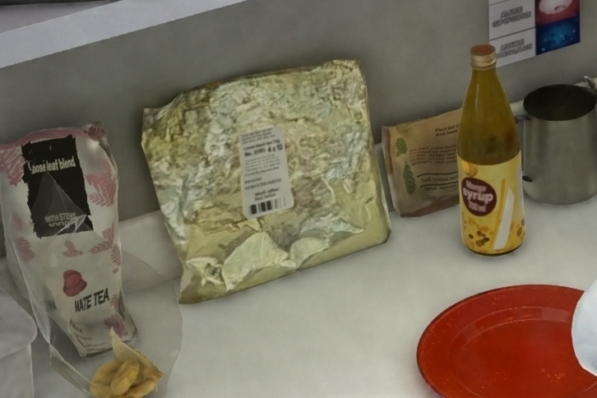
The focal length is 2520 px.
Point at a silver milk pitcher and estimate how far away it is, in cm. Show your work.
Position in the image: (562, 147)
Edge pixels: (555, 84), (561, 205)
Size in pixels = sqrt((561 - 555)**2 + (205 - 84)**2) = 121 px
Real size ~ 15.4 cm
Depth = focal length * real size / size in pixels = 2520 * 15.4 / 121 = 320.7 cm
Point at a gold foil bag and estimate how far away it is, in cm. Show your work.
Position in the image: (304, 178)
Edge pixels: (158, 203), (375, 154)
Size in pixels = sqrt((375 - 158)**2 + (203 - 154)**2) = 222 px
Real size ~ 27.5 cm
Depth = focal length * real size / size in pixels = 2520 * 27.5 / 222 = 312.2 cm
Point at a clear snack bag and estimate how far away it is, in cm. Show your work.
Position in the image: (105, 328)
Edge pixels: (11, 236), (170, 375)
Size in pixels = sqrt((170 - 11)**2 + (375 - 236)**2) = 211 px
Real size ~ 23.6 cm
Depth = focal length * real size / size in pixels = 2520 * 23.6 / 211 = 281.9 cm
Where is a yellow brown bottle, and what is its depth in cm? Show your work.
Position in the image: (490, 192)
Edge pixels: (457, 163), (521, 160)
Size in pixels = sqrt((521 - 457)**2 + (163 - 160)**2) = 64 px
Real size ~ 7.7 cm
Depth = focal length * real size / size in pixels = 2520 * 7.7 / 64 = 303.2 cm
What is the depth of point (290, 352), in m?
2.932
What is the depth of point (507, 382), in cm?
285.1
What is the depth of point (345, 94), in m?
3.029
